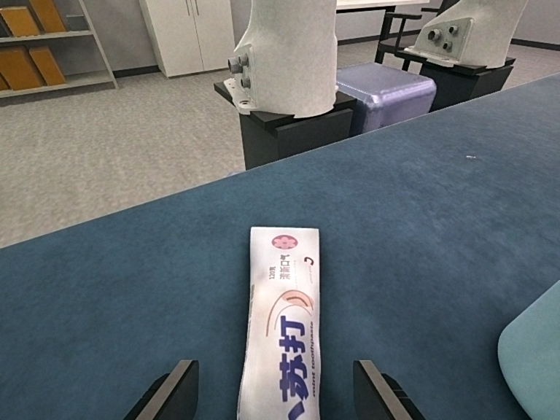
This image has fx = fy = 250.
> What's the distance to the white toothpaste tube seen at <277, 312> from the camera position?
The camera is 13.3 centimetres from the white toothpaste tube seen at <277, 312>.
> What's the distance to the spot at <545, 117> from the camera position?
The camera is 37.7 centimetres from the spot at <545, 117>.
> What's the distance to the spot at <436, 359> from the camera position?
The camera is 14.1 centimetres from the spot at <436, 359>.
